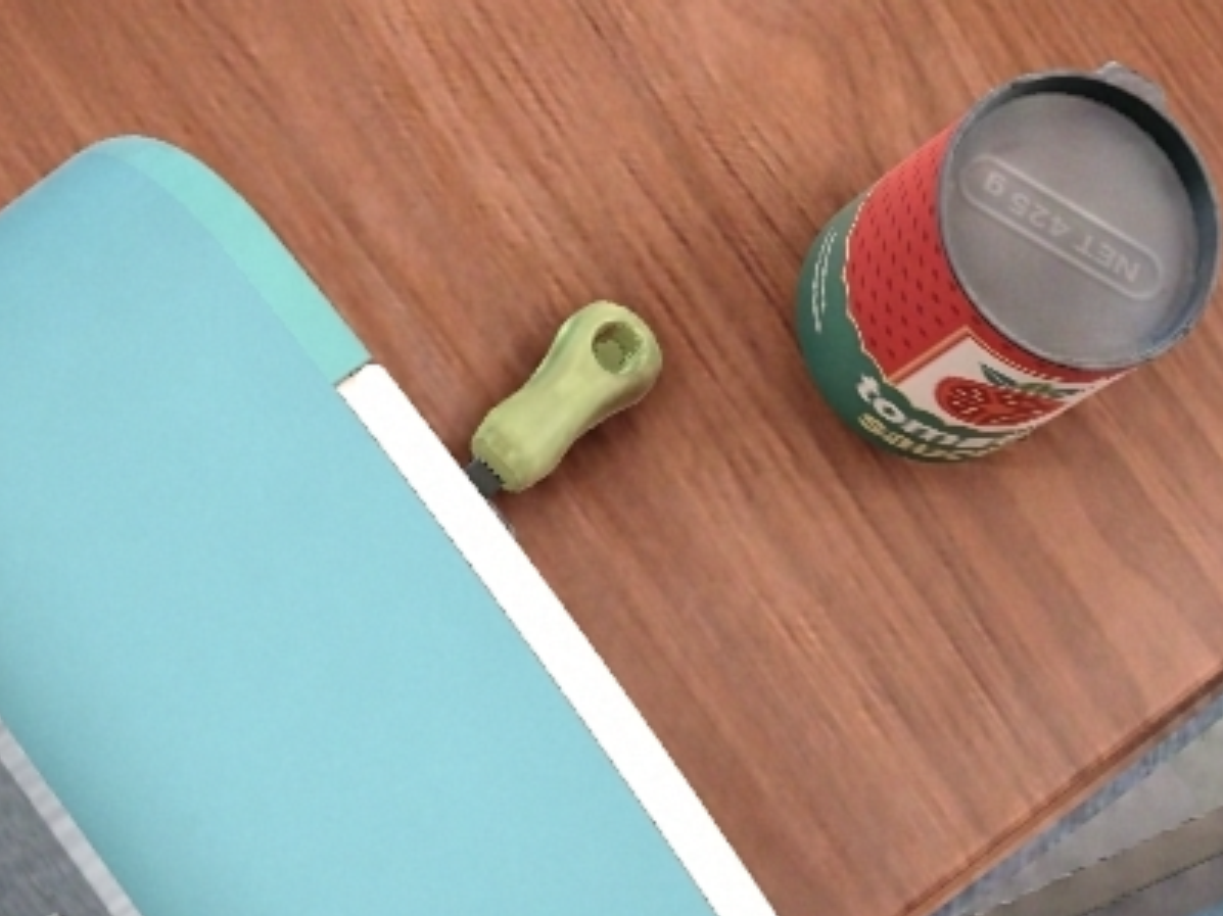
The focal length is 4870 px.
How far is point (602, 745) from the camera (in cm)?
88.1
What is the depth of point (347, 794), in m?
0.864
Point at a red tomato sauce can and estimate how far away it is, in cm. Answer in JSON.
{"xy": [1003, 326], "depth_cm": 100.2}
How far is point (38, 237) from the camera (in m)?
0.876
